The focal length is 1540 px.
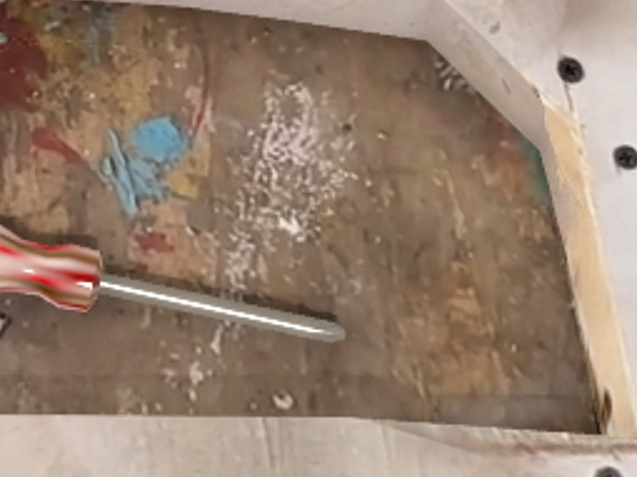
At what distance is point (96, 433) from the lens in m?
0.394

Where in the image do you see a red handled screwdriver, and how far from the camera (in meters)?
(71, 278), 0.422 meters

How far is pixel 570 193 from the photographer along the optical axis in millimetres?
459

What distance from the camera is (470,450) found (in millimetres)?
416

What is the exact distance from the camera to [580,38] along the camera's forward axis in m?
0.476

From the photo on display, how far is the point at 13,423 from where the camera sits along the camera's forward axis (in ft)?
1.280
